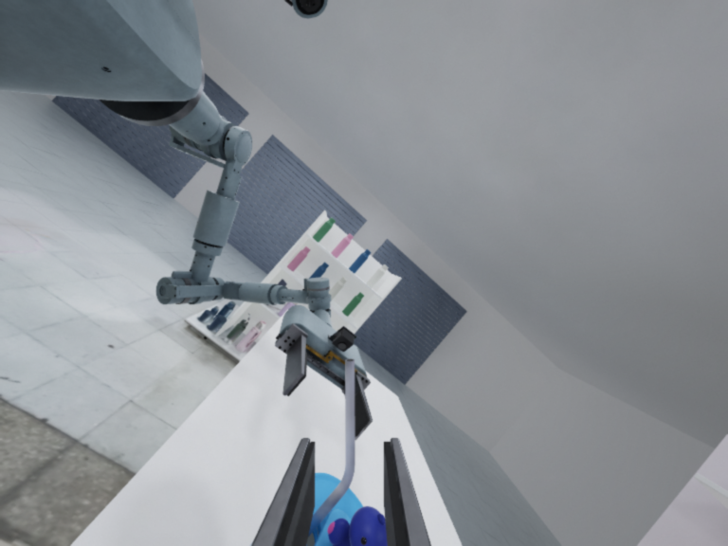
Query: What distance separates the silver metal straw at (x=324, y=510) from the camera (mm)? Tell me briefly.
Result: Depth: 147 mm.
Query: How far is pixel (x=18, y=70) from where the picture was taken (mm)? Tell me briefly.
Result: Looks like 261 mm.
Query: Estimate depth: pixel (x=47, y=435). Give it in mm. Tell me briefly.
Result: Around 947 mm.
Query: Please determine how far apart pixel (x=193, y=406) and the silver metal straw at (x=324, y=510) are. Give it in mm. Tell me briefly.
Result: Roughly 1811 mm in a straight line.
